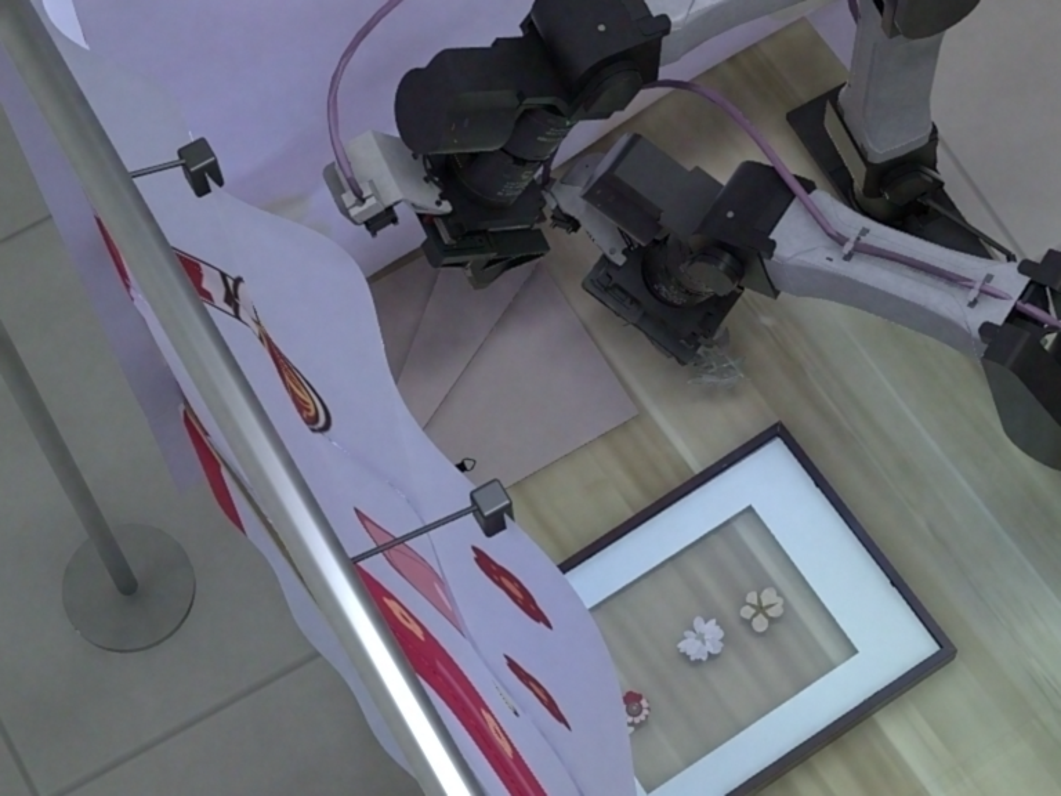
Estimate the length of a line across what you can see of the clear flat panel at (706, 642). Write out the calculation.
Real size ≈ 15.9 cm
Opposite edges: (632, 692), (804, 577)
Size in the image = √((804 - 632)² + (692 - 577)²) = 207 px
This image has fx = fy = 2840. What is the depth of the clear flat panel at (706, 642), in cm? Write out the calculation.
Depth = focal length · real size / size in the image = 2840 · 15.9 / 207 = 218.1 cm
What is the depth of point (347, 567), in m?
1.123
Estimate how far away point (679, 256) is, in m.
2.011
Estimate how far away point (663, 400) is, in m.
2.253
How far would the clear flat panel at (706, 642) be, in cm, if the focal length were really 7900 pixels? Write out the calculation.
Depth = focal length · real size / size in the image = 7900 · 15.9 / 207 = 606.8 cm
